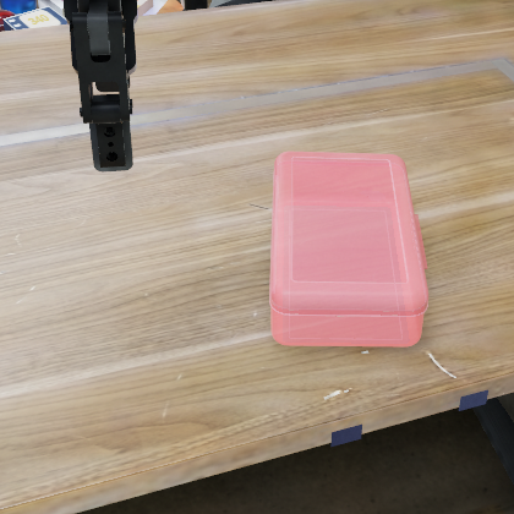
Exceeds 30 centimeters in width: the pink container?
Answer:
No
